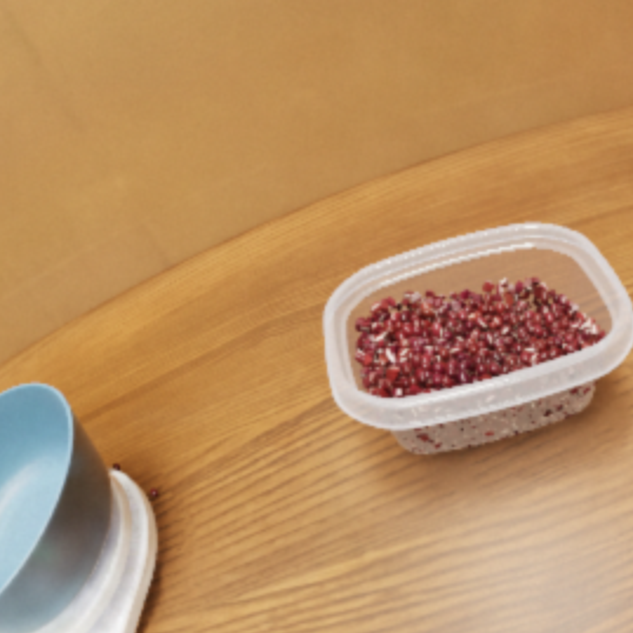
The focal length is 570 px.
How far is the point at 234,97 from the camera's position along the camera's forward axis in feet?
1.619

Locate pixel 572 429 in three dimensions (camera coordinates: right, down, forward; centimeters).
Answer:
(14.6, 5.8, 29.6)

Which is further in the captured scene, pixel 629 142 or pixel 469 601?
pixel 629 142

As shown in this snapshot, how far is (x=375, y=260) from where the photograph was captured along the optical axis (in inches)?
18.43

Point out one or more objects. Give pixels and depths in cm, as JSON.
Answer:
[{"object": "clear plastic container", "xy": [518, 257], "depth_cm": 32.8}, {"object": "bowl", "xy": [36, 462], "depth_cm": 36.7}, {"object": "dark red beans", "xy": [384, 382], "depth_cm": 28.8}]

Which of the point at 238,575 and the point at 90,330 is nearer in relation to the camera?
the point at 238,575

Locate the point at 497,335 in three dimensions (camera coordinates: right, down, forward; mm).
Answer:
(102, 8, 313)

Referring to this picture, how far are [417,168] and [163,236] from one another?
0.849 feet

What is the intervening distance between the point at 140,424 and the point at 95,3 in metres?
0.357

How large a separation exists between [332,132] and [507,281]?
26.9 centimetres

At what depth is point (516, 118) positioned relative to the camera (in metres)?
0.548

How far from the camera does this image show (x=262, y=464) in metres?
0.355

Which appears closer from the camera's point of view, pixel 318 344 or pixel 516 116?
pixel 318 344

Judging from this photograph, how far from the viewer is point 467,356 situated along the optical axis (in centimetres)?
30.7

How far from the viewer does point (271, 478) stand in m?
0.344

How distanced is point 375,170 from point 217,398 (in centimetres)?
28.8

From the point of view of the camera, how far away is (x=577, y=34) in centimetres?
49.3

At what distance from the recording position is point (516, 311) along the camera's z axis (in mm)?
321
